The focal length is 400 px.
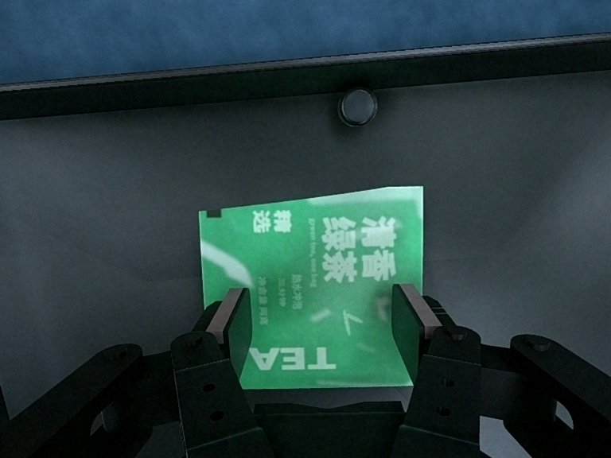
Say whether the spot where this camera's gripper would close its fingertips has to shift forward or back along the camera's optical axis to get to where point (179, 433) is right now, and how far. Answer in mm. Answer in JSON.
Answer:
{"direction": "forward", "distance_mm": 38}

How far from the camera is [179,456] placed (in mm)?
192

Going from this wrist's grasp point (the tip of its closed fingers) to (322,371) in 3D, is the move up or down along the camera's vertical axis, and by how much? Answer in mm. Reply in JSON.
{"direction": "down", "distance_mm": 30}

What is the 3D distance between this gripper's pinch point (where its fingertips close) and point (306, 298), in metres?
0.01

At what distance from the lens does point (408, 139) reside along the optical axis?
15.1 centimetres

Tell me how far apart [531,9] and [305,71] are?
0.303ft

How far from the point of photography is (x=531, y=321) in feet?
0.56

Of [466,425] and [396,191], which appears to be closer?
[466,425]

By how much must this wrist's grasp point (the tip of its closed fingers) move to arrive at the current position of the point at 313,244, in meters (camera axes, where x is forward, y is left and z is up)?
(0.009, 0.003, 0.025)

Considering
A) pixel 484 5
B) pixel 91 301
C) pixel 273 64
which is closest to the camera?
pixel 273 64

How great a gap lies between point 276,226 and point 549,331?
125 mm

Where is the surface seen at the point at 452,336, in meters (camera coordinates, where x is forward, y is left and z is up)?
(0.106, -0.039, -0.028)

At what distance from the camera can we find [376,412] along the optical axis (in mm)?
81

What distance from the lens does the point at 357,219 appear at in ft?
0.52

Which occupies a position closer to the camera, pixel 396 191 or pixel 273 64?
pixel 273 64

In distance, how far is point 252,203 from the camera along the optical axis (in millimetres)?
159

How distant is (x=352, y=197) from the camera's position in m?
0.16

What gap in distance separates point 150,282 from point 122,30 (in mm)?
99

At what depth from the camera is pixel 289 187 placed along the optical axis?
15.7cm

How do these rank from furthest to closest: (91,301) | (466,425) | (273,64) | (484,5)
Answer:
(91,301) > (484,5) > (273,64) > (466,425)

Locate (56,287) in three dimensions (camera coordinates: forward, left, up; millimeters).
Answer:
(168, 103, -24)

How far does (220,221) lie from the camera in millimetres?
161

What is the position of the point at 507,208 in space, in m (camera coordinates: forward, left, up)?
(0.160, -0.080, 0.008)

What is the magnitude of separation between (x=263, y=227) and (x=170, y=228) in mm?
38

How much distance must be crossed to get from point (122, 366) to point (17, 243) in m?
0.10
